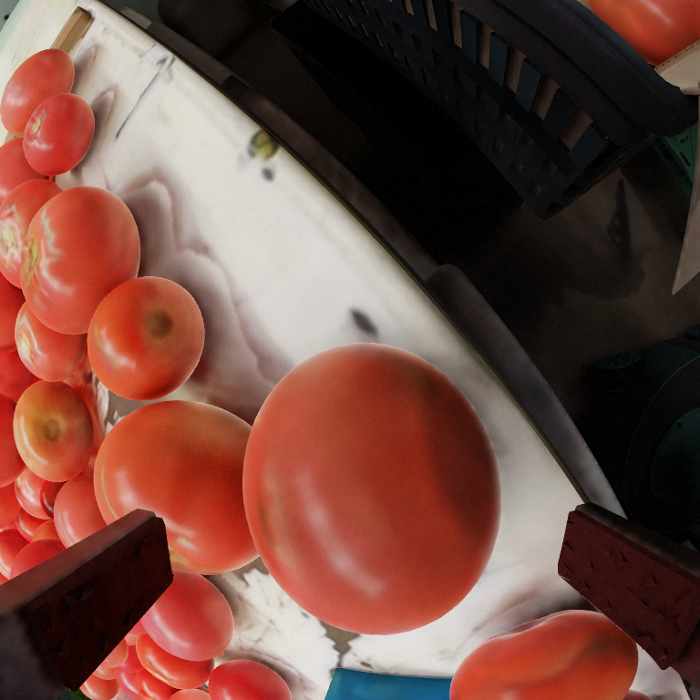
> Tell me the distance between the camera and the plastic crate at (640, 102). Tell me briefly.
The depth is 3.1 inches.
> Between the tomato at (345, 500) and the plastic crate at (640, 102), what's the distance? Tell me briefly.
6.8 inches or so.
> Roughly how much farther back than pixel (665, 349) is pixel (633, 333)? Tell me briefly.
Looks like 5.3 inches.
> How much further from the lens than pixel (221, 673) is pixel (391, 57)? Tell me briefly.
Pixel (391, 57) sits 4.0 inches further back.
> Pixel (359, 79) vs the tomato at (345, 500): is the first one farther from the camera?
yes
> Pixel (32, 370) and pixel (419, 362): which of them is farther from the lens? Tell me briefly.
Pixel (32, 370) lies farther out.
